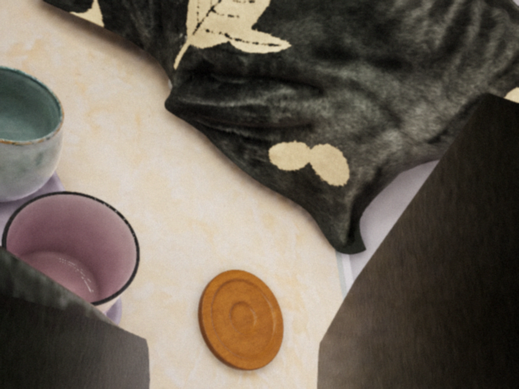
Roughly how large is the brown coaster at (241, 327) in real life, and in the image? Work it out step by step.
True size ≈ 11.0 cm
Edge pixels: (224, 271), (256, 369)
Size in the image = sqrt((256 - 224)^2 + (369 - 271)^2) = 103 px
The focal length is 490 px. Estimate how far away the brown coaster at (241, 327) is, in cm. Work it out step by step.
Distance from the camera = focal length * true size / size in the image = 490 * 11.0 / 103 = 52.3 cm
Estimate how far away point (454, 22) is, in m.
0.48
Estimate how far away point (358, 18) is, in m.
0.48
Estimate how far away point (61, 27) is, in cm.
57.4
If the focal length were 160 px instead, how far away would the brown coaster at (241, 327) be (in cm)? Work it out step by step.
Distance from the camera = focal length * true size / size in the image = 160 * 11.0 / 103 = 17.1 cm
